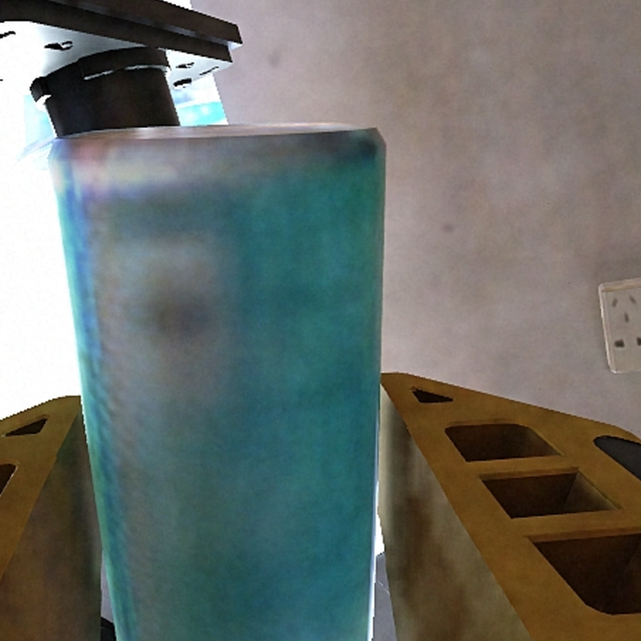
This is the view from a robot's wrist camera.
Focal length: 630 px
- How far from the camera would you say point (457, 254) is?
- 598 millimetres
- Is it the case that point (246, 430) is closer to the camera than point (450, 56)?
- Yes
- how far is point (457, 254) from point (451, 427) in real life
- 536 millimetres
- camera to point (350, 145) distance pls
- 66 millimetres
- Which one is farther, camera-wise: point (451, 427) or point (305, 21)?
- Point (305, 21)
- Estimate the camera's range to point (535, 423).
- 79 millimetres
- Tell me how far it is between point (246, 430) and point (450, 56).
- 550 millimetres
